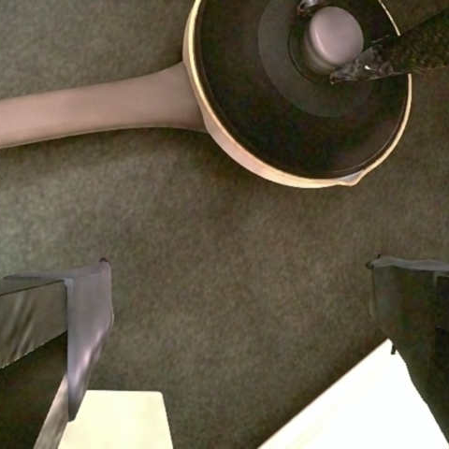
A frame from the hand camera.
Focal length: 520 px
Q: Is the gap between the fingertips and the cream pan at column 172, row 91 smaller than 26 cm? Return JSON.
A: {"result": true}
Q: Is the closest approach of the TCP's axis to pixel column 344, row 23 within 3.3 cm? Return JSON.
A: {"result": false}
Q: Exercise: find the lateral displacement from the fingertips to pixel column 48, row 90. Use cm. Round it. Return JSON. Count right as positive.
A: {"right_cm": -8}
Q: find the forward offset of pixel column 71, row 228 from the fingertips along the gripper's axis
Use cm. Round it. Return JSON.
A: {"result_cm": 11}
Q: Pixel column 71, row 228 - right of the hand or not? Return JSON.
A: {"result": false}
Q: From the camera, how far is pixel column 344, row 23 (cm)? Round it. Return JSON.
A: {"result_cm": 22}
